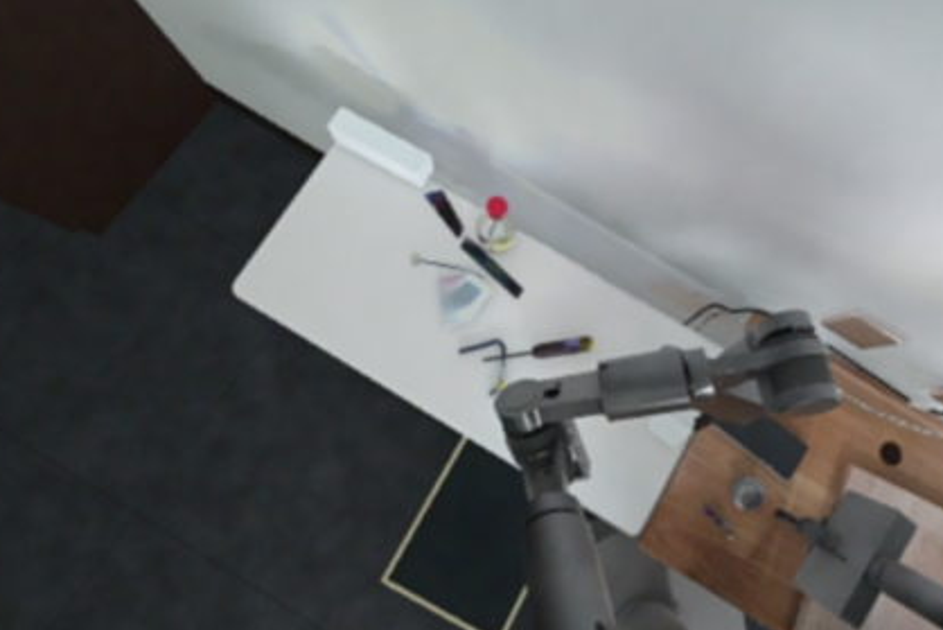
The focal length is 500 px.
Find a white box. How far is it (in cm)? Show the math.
Location: (411, 161)
Opposite edges: (331, 120), (430, 173)
Span in the image = √((430 - 331)² + (173 - 120)²) = 112 px
Real span ≈ 19.7 cm
Distance = focal length · real span / span in the image = 500 · 19.7 / 112 = 87.9 cm
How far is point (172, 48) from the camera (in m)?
1.464
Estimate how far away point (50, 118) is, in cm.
127.8
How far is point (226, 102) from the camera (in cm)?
167.8
